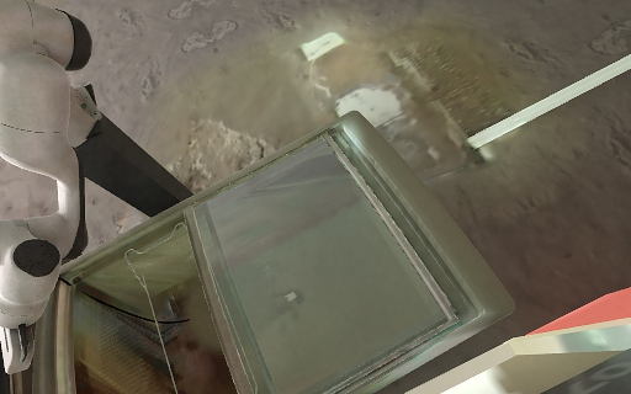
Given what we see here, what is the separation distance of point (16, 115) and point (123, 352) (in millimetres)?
838

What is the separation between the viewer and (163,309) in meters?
1.434

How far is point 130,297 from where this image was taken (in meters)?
1.343

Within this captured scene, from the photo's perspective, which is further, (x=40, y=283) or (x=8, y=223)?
(x=8, y=223)

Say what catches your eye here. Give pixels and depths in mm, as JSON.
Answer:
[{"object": "glass sliding lid", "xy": [355, 160], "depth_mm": 1032}]

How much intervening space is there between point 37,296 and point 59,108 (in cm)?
34.0

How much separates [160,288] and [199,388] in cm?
39.0

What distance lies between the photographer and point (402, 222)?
2.954ft

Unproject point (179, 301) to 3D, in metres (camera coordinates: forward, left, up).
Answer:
(1.437, 0.523, -0.400)

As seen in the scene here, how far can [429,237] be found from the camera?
34.23 inches

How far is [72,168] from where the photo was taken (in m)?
0.701

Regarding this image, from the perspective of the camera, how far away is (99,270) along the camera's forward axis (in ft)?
3.609

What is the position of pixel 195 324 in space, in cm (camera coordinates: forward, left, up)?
(139.1, 44.7, -47.4)

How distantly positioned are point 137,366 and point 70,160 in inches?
30.78

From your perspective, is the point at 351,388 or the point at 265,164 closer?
the point at 351,388

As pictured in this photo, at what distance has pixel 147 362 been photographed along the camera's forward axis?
1239 millimetres

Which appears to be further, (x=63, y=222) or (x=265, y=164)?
(x=265, y=164)

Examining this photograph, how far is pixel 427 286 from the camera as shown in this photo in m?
0.816
